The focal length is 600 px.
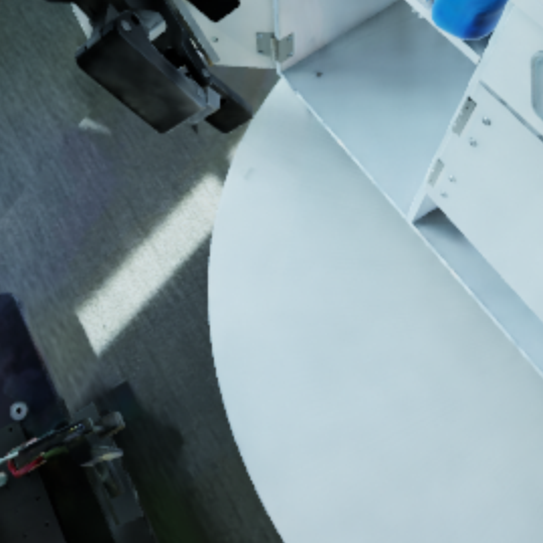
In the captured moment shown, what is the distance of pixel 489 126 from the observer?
1.469ft

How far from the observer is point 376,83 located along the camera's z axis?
749mm

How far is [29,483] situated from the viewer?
2.018 feet

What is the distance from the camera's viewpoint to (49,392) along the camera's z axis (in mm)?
652

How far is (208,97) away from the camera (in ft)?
0.937

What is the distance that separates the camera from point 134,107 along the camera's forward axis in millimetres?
262
